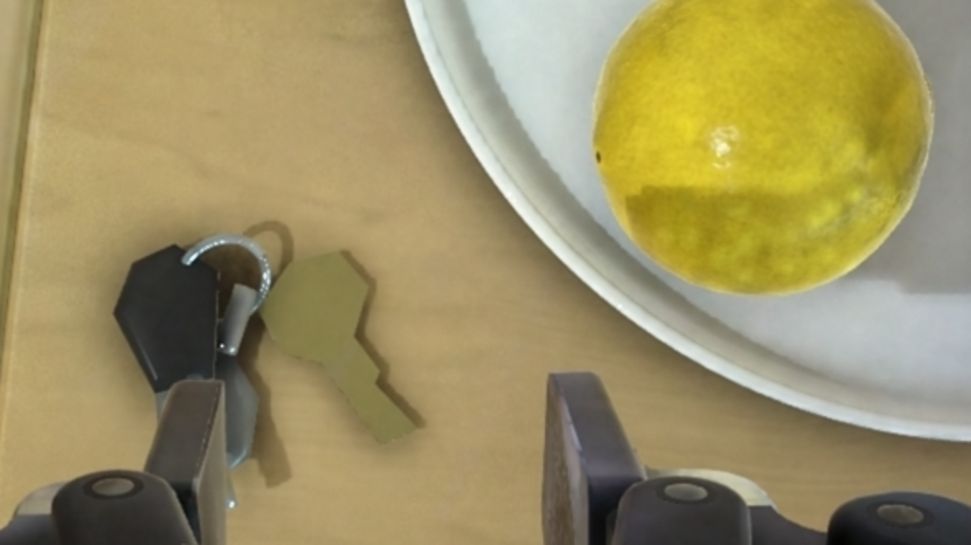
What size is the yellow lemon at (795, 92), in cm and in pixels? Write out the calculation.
True size ≈ 6.5 cm
Endpoints: (639, 249), (880, 8)
Apparent size = √((880 - 639)² + (249 - 8)²) = 341 px
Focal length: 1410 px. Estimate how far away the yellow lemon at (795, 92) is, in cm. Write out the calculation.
Distance = focal length × true size / apparent size = 1410 × 6.5 / 341 = 26.9 cm
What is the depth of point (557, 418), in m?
0.170
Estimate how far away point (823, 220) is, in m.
0.269
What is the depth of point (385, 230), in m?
0.329
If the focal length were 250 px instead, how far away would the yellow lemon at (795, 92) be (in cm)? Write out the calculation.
Distance = focal length × true size / apparent size = 250 × 6.5 / 341 = 4.8 cm
